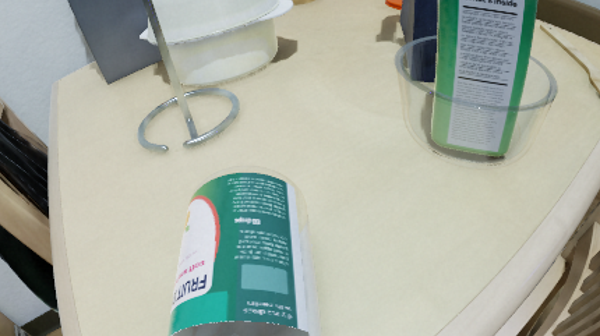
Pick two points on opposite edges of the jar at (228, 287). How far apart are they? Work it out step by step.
Actual size ≈ 7.1 cm
Endpoints: (174, 287), (316, 287)
Size in pixels = 316 - 174 = 142 px
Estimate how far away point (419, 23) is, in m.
0.339
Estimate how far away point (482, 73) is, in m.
0.227
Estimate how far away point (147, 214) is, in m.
0.320
